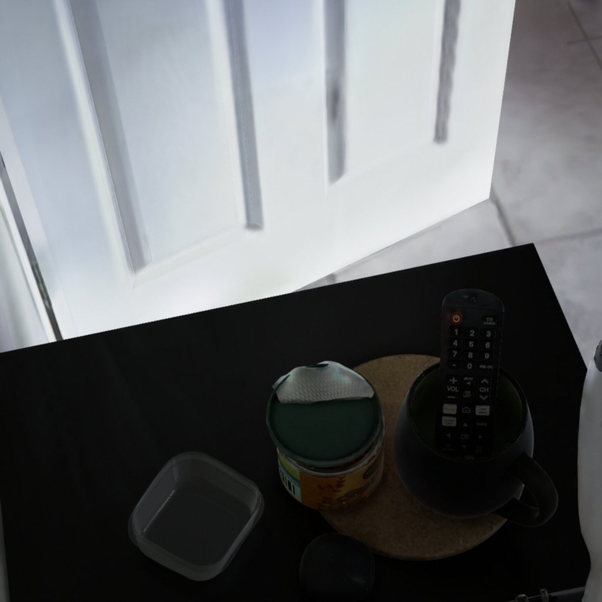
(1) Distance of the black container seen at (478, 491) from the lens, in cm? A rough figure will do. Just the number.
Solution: 92
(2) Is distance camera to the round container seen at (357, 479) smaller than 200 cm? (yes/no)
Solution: yes
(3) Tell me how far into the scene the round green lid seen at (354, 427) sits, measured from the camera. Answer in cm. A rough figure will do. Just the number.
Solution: 96
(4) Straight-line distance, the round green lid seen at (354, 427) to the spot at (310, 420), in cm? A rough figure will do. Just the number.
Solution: 3
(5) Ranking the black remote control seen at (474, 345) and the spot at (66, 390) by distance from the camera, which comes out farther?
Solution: spot at (66, 390)
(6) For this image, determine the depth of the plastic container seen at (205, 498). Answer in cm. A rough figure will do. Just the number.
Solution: 101
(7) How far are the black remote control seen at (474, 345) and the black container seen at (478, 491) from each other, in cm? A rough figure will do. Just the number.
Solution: 11
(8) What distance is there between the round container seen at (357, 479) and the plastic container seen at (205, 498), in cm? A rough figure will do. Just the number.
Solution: 13
